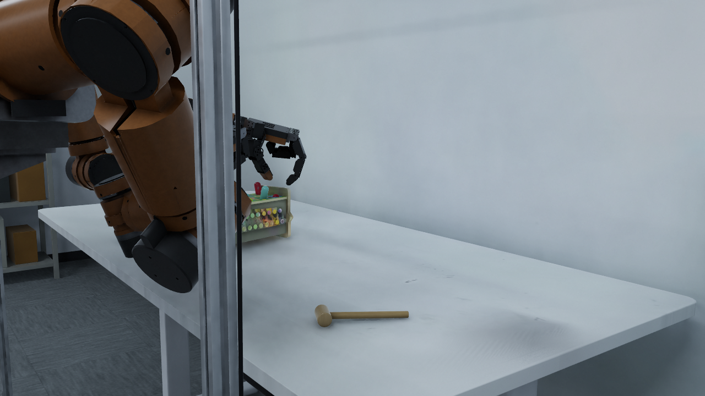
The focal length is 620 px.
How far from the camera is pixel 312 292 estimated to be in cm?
120.2

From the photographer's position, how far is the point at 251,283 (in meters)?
1.26

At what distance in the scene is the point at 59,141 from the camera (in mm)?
990

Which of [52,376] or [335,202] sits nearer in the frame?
[335,202]

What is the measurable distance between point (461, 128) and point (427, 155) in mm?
153

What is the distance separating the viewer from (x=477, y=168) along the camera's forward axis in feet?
5.44

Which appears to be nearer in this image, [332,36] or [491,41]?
[491,41]

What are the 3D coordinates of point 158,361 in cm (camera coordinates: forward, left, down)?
(285.1, 88.7, 75.1)

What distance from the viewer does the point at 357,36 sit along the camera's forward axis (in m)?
2.02

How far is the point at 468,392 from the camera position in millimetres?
797

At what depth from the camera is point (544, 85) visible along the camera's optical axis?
146.8 centimetres

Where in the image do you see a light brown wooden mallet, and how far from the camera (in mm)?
(324,312), 1014 mm

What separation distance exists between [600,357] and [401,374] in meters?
0.77

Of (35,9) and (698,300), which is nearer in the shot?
(35,9)

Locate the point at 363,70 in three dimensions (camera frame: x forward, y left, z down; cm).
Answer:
(201.2, -3.6, -41.2)

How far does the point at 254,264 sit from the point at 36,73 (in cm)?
71.5

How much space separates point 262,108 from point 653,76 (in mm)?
1639

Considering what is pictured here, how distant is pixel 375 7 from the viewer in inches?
76.32
